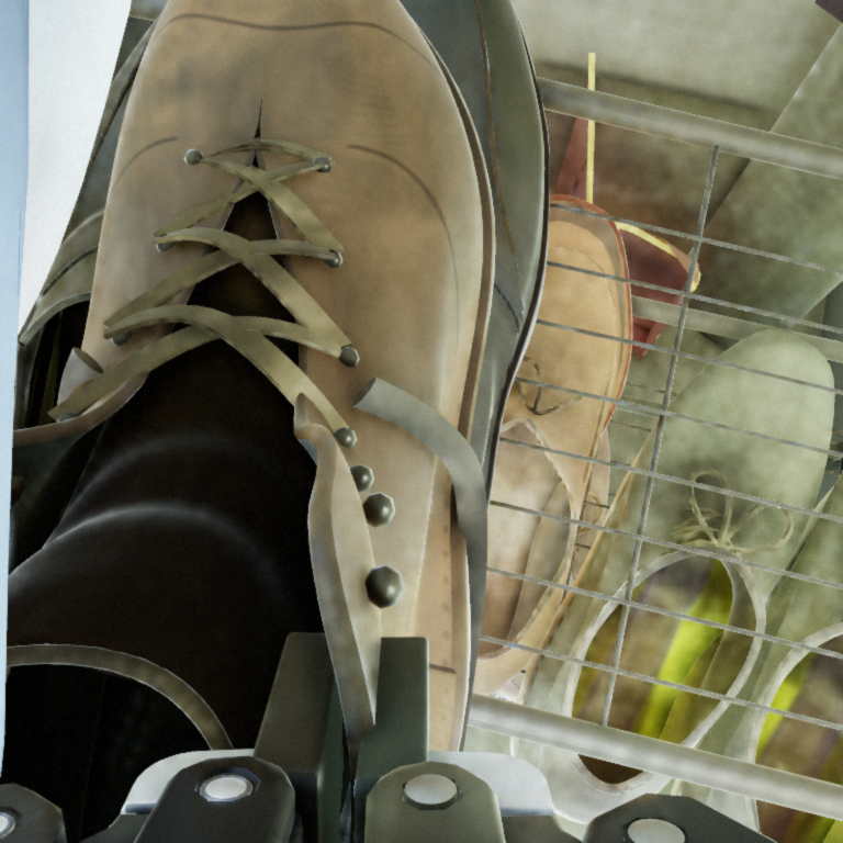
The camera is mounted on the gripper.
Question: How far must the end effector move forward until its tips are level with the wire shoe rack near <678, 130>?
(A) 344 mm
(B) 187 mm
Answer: (A)

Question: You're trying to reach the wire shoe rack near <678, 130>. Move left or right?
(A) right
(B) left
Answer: (A)

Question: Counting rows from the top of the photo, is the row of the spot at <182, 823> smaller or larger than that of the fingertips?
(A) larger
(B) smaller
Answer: (A)

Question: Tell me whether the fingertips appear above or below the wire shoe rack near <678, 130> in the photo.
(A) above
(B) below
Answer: (B)

